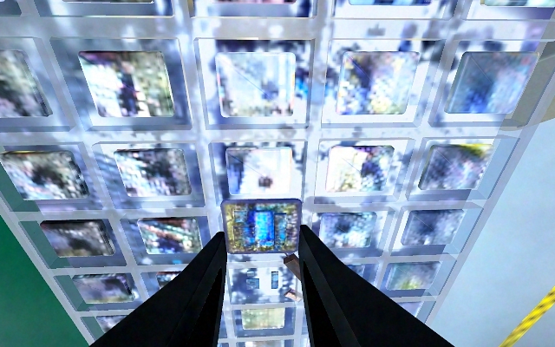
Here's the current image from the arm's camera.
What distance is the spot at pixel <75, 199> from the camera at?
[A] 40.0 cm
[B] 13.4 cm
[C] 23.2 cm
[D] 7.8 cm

B

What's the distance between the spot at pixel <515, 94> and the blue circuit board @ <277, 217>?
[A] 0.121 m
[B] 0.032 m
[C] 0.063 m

A

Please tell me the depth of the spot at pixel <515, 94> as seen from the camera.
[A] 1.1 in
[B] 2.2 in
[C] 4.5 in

C

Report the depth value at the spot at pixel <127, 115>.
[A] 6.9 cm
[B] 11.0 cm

B

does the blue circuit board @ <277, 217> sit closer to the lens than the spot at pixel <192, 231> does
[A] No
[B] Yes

B

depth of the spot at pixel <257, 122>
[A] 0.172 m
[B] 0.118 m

B

